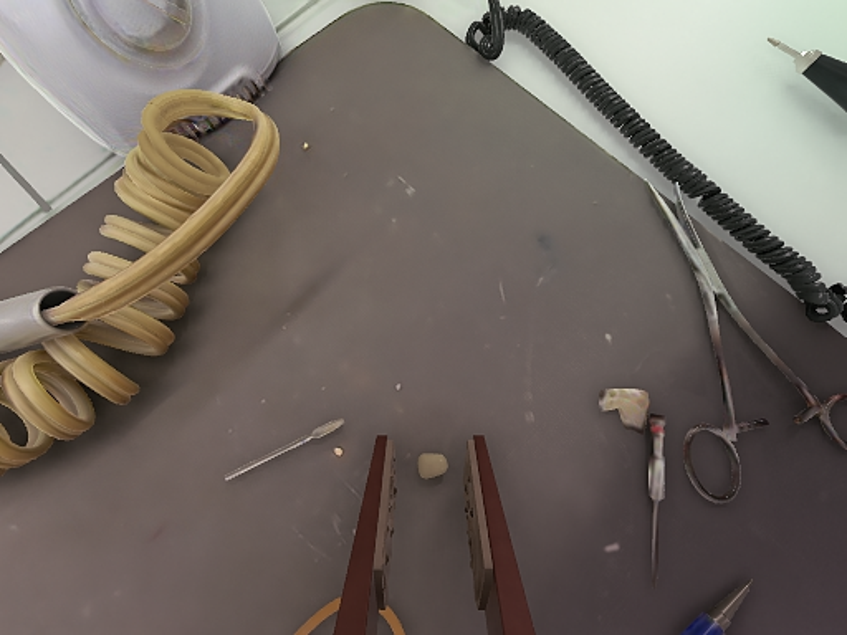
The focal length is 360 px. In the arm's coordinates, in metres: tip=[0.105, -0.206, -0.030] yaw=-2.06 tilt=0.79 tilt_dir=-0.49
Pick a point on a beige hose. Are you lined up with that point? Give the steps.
Beige hose: pixel (172, 252)
Going straight down, the gripper lands at: (429, 457)
Gap right in the picture ≈ -0.071 m
Gap up in the picture ≈ 0.059 m
Picture right, in the arm's axes = (cos(yaw), sin(yaw)) = (cos(-2.06), sin(-2.06)) = (-0.470, -0.883)
Picture up, in the arm's axes = (-sin(yaw), cos(yaw)) = (0.883, -0.470)
Move = gap right × picture right + gap up × picture up = -0.071 × (-0.470, -0.883) + 0.059 × (0.883, -0.470) = (0.085, 0.035) m
New position = tip + move = (0.105, -0.206) + (0.085, 0.035) = (0.190, -0.171) m
Length of the move = √(0.085² + 0.035²) = 0.092 m
Lined up (within 0.02 m)? 0.092 ≥ 0.02, so no
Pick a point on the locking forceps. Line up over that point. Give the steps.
Locking forceps: pixel (693, 248)
Going straight down, the gripper lands at: (429, 457)
Gap right in the picture ≈ 0.116 m
Gap up in the picture ≈ 0.084 m
Picture right, in the arm's axes = (cos(yaw), sin(yaw)) = (cos(-2.06), sin(-2.06)) = (-0.470, -0.883)
Picture up, in the arm's axes = (-sin(yaw), cos(yaw)) = (0.883, -0.470)
Move = gap right × picture right + gap up × picture up = 0.116 × (-0.470, -0.883) + 0.084 × (0.883, -0.470) = (0.020, -0.142) m
New position = tip + move = (0.105, -0.206) + (0.020, -0.142) = (0.125, -0.348) m
Length of the move = √(0.020² + (-0.142)²) = 0.143 m
Lined up before the move (within 0.02 m)? 0.143 ≥ 0.02, so no
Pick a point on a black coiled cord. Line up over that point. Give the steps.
Black coiled cord: pixel (675, 166)
Going straight down, the gripper lands at: (429, 457)
Gap right in the picture ≈ 0.115 m
Gap up in the picture ≈ 0.125 m
Picture right, in the arm's axes = (cos(yaw), sin(yaw)) = (cos(-2.06), sin(-2.06)) = (-0.470, -0.883)
Picture up, in the arm's axes = (-sin(yaw), cos(yaw)) = (0.883, -0.470)
Move = gap right × picture right + gap up × picture up = 0.115 × (-0.470, -0.883) + 0.125 × (0.883, -0.470) = (0.056, -0.160) m
New position = tip + move = (0.105, -0.206) + (0.056, -0.160) = (0.161, -0.366) m
Length of the move = √(0.056² + (-0.160)²) = 0.170 m
Lined up before the move (within 0.02 m)? 0.170 ≥ 0.02, so no
